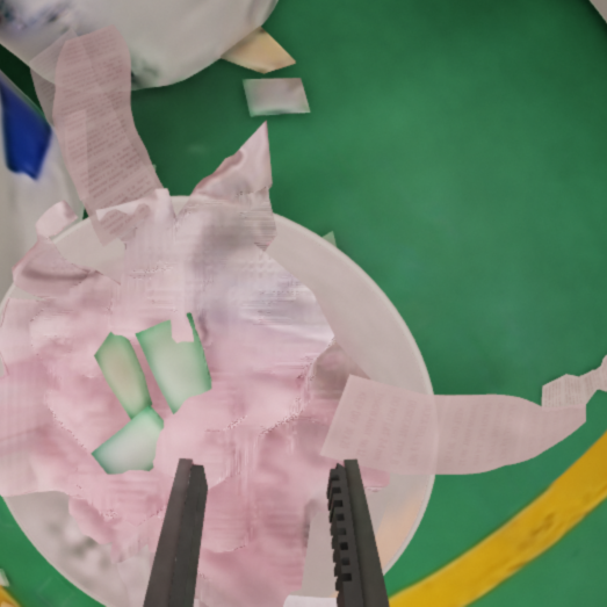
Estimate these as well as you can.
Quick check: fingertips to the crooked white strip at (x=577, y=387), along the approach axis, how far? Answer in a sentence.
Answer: Along the tool axis, the crooked white strip at (x=577, y=387) sits beyond the tool tip by 8.3 centimeters.
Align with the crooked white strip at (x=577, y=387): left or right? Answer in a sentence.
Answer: From the hand's current position, the crooked white strip at (x=577, y=387) is to the right.
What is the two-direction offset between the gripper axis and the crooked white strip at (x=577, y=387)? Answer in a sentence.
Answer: In the tool frame, pointing the fingers straight at the crooked white strip at (x=577, y=387) calls for a shift of 18.8 centimeters to the right and 6.0 centimeters down.
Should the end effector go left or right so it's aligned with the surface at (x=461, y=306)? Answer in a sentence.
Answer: To bring the tool in line with the surface at (x=461, y=306), nudge it right.
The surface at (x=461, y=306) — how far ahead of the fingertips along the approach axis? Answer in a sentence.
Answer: The approach-axis offset between the TCP and the surface at (x=461, y=306) is 11.6 centimeters.
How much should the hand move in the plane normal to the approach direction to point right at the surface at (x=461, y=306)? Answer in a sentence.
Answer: In the gripper's own frame, pointing the fingers straight at the surface at (x=461, y=306) calls for a shift of 10.4 centimeters to the right and 1.9 centimeters down.
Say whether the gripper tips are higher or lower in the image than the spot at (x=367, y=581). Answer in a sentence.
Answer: The gripper tips are higher in the image.
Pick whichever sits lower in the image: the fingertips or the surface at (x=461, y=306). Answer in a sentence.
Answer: In the image, the fingertips appear lower than the surface at (x=461, y=306).
